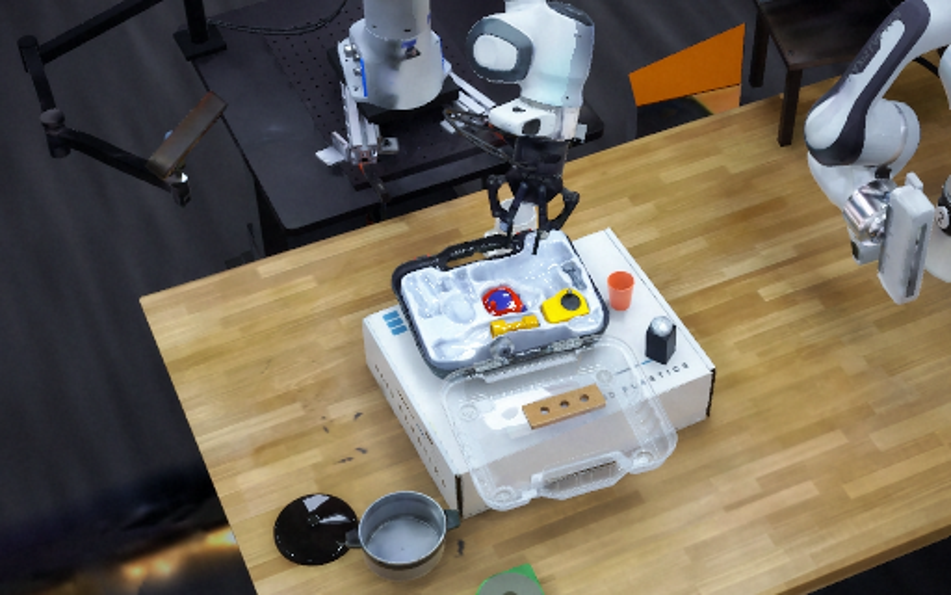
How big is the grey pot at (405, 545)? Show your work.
Actual size ≈ 13.0 cm
Edges: (371, 568), (434, 501)
Apparent size = √((434 - 371)² + (568 - 501)²) = 92 px
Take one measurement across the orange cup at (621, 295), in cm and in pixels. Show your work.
Actual size ≈ 5.8 cm
Edges: (621, 271), (621, 310)
Apparent size = 310 - 271 = 39 px
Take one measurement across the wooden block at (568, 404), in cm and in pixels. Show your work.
Actual size ≈ 11.6 cm
Edges: (525, 418), (601, 395)
Apparent size = √((601 - 525)² + (418 - 395)²) = 79 px
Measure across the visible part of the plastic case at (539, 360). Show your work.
Actual size ≈ 26.1 cm
Edges: (440, 402), (603, 334)
Apparent size = √((603 - 440)² + (402 - 334)²) = 177 px
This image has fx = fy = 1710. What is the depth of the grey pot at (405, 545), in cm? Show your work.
Distance = focal length · actual size / apparent size = 1710 · 13.0 / 92 = 241.6 cm
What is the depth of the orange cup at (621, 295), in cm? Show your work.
Distance = focal length · actual size / apparent size = 1710 · 5.8 / 39 = 254.3 cm
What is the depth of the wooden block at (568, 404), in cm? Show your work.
Distance = focal length · actual size / apparent size = 1710 · 11.6 / 79 = 251.1 cm
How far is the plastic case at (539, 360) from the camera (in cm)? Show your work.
Distance = focal length · actual size / apparent size = 1710 · 26.1 / 177 = 252.2 cm
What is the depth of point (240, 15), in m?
3.236
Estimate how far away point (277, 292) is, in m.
2.762
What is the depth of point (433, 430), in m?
2.423
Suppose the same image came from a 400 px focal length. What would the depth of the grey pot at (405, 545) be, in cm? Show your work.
Distance = focal length · actual size / apparent size = 400 · 13.0 / 92 = 56.5 cm
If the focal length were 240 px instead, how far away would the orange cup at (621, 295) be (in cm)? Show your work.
Distance = focal length · actual size / apparent size = 240 · 5.8 / 39 = 35.7 cm
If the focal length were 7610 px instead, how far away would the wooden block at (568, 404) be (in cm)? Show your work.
Distance = focal length · actual size / apparent size = 7610 · 11.6 / 79 = 1117.4 cm
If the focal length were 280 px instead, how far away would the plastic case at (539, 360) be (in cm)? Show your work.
Distance = focal length · actual size / apparent size = 280 · 26.1 / 177 = 41.3 cm
